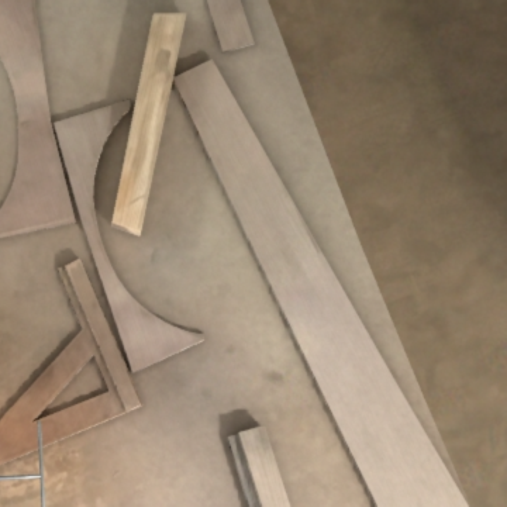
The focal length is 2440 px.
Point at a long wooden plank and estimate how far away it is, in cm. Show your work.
Location: (299, 286)
Endpoints: (283, 313), (338, 281)
Span in the image = sqrt((338 - 283)^2 + (313 - 281)^2) = 64 px
Real span: about 12.8 cm
Distance from the camera = focal length * real span / span in the image = 2440 * 12.8 / 64 = 488.0 cm
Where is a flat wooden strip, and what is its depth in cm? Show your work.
Location: (227, 34)
Endpoints: (214, 27), (246, 16)
Span in the image = sqrt((246 - 214)^2 + (27 - 16)^2) = 34 px
Real span: about 6.9 cm
Distance from the camera = focal length * real span / span in the image = 2440 * 6.9 / 34 = 495.2 cm
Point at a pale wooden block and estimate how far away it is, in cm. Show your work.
Location: (152, 68)
Endpoints: (126, 232), (170, 12)
Span in the image = sqrt((170 - 126)^2 + (232 - 12)^2) = 224 px
Real span: about 46.0 cm
Distance from the camera = focal length * real span / span in the image = 2440 * 46.0 / 224 = 501.1 cm
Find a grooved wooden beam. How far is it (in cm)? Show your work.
Location: (252, 468)
Endpoints: (239, 477), (277, 465)
Span in the image = sqrt((277 - 239)^2 + (477 - 465)^2) = 40 px
Real span: about 7.6 cm
Distance from the camera = focal length * real span / span in the image = 2440 * 7.6 / 40 = 463.6 cm
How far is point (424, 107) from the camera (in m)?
5.68
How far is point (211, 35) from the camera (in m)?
4.91
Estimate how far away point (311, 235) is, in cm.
479.3
